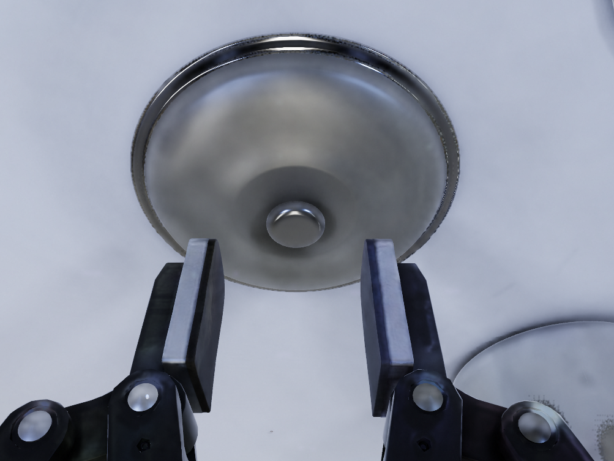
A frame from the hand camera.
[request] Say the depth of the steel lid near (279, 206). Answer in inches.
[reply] 5.7 in
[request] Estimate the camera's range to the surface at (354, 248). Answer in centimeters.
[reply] 16.4 cm
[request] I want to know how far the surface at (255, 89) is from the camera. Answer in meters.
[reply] 0.130 m
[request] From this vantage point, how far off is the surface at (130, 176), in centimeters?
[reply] 15.7 cm
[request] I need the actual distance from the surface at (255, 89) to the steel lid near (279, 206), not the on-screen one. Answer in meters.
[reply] 0.031 m
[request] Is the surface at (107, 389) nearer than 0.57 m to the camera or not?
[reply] yes
